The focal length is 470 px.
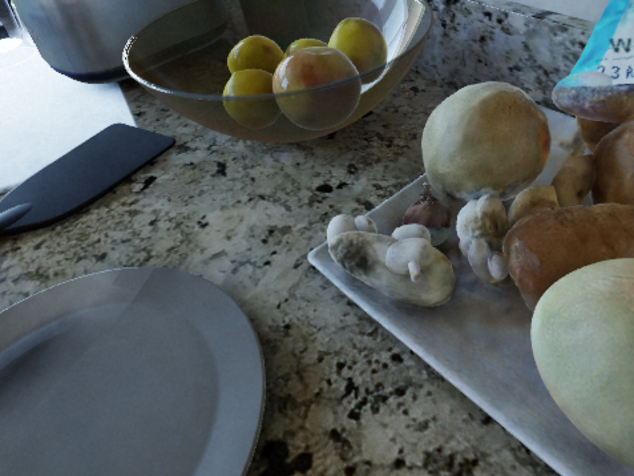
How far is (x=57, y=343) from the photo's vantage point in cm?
33.2

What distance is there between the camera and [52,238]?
42.4cm

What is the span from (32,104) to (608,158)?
0.643 meters

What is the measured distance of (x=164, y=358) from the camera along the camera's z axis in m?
0.311

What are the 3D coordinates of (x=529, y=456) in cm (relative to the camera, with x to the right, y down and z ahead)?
(10.9, 11.1, 24.3)

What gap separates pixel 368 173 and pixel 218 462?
25.8 cm

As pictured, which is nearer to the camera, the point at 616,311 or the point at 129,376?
the point at 616,311

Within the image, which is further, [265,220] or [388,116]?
[388,116]

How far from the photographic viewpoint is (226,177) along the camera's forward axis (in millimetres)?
451

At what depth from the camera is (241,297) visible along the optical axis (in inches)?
13.67

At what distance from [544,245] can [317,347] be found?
0.151 meters

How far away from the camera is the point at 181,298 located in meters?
0.340

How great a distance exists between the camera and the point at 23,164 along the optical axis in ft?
1.694

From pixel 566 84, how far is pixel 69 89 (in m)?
0.598

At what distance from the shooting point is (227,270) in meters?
0.367

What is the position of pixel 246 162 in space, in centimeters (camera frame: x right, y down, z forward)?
(-6.6, -7.4, 46.4)

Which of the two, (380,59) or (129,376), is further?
(380,59)
